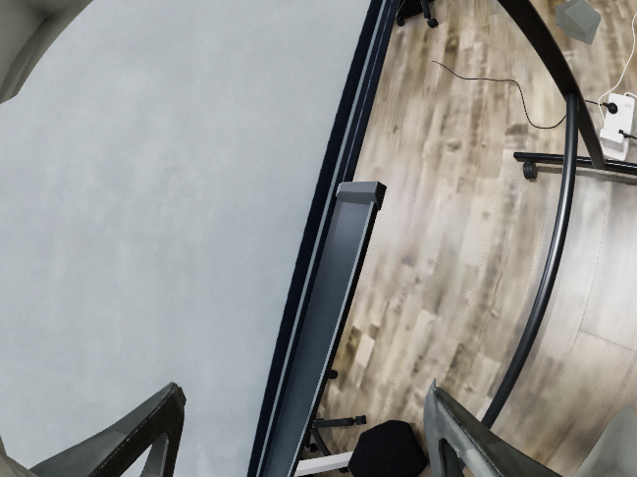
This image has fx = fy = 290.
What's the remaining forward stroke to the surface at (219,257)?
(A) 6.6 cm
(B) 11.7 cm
(A)
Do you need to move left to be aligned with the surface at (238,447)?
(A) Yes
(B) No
(A)
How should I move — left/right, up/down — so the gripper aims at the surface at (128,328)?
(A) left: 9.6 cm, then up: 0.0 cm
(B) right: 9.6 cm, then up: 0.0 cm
(A)
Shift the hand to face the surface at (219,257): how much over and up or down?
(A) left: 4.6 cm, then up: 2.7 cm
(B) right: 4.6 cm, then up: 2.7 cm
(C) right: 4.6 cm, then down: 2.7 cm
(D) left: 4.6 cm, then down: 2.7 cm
(A)
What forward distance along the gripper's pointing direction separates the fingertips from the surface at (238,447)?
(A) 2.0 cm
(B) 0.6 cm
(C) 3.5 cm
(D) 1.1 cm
(C)
